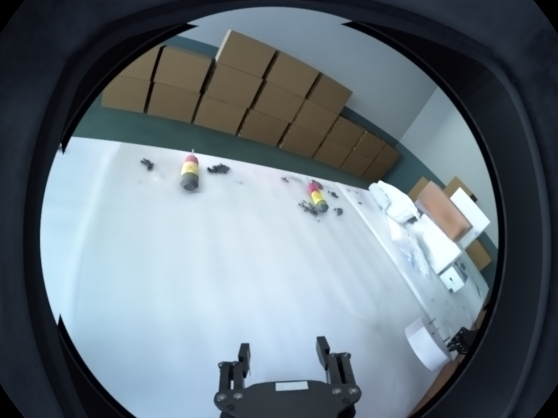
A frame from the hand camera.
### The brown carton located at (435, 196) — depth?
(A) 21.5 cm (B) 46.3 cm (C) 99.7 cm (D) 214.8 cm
C

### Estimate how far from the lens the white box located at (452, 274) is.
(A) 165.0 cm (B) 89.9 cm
B

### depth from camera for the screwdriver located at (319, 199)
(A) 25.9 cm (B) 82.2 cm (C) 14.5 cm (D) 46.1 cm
B

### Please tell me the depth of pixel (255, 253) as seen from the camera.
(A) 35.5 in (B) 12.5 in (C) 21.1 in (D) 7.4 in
C

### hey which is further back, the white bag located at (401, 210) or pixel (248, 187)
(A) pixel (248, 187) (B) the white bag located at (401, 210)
B

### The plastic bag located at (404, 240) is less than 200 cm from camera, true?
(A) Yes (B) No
A

